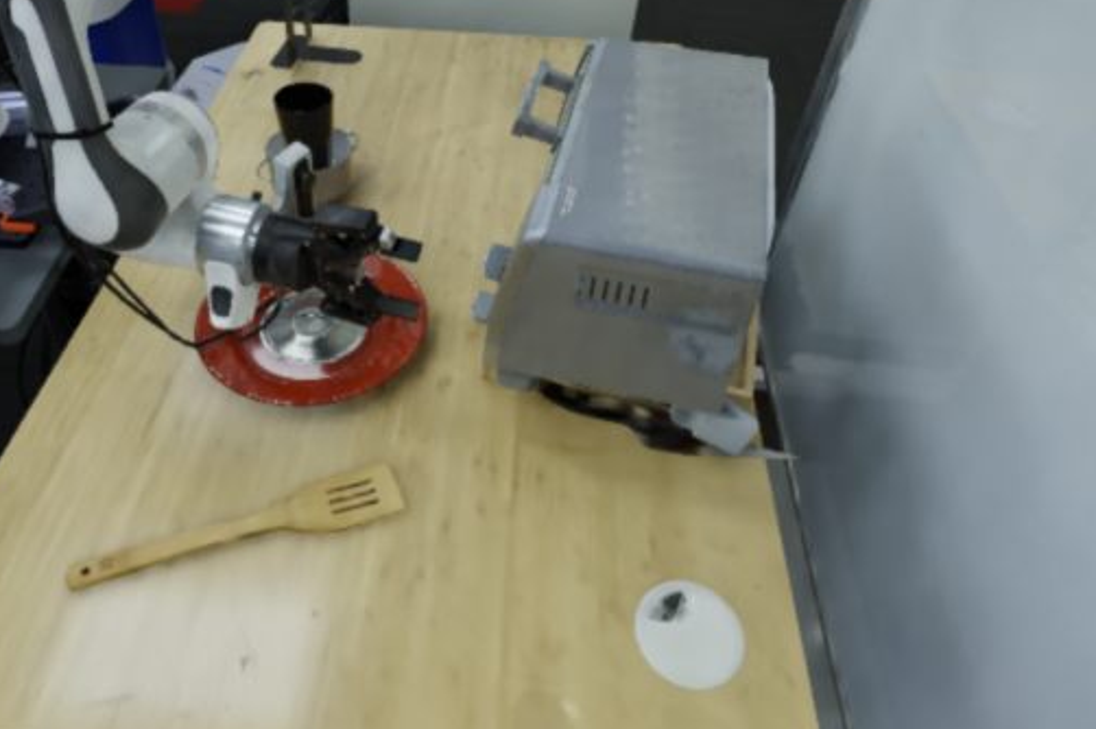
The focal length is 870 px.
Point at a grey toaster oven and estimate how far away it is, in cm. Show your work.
Position in the image: (680, 201)
Opposite edges: (520, 226), (765, 259)
Size in the image = sqrt((765 - 520)^2 + (259 - 226)^2) = 247 px
True size ≈ 20.1 cm
Depth = focal length * true size / size in the image = 870 * 20.1 / 247 = 70.8 cm
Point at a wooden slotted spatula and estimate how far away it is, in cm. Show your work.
Position in the image: (313, 516)
Opposite edges: (74, 591), (396, 483)
Size in the image = sqrt((396 - 74)^2 + (591 - 483)^2) = 340 px
True size ≈ 29.5 cm
Depth = focal length * true size / size in the image = 870 * 29.5 / 340 = 75.5 cm
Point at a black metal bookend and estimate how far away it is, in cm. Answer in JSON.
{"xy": [295, 51], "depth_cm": 145.1}
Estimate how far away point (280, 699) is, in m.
0.69
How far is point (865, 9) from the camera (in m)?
1.24
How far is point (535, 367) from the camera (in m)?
0.83
